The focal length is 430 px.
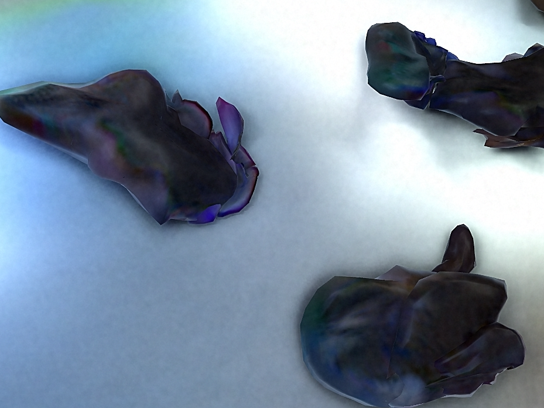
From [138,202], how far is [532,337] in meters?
0.14

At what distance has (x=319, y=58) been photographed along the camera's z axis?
0.523 feet

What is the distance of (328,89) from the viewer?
0.16 meters

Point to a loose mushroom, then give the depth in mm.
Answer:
(420, 66), 137 mm

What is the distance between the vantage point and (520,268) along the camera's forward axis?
0.492 feet

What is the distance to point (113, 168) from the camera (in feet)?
0.42

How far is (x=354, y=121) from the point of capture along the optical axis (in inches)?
6.13

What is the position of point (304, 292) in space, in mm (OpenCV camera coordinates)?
(11, 29, 143)

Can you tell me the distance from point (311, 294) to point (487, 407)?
0.225 feet

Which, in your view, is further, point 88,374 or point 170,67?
point 170,67

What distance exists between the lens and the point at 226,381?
0.447 feet

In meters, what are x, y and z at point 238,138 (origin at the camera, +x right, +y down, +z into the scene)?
(-0.011, -0.023, 0.148)

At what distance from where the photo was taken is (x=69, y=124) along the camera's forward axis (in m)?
0.13

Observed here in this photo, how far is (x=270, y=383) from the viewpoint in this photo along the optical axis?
5.39 inches

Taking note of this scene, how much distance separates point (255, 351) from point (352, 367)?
0.03 metres

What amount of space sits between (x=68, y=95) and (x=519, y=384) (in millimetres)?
174
